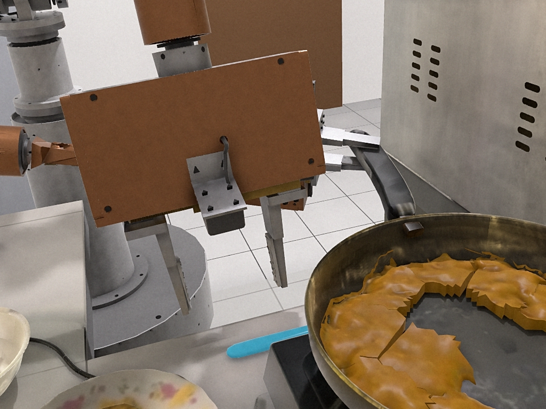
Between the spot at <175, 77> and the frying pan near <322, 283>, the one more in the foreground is the spot at <175, 77>.
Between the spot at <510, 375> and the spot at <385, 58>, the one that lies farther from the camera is the spot at <385, 58>.
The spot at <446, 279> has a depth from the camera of 490mm.
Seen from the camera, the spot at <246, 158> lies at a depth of 359mm.
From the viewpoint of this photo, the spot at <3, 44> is 1957mm away.
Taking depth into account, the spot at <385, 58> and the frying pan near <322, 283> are 575mm apart.
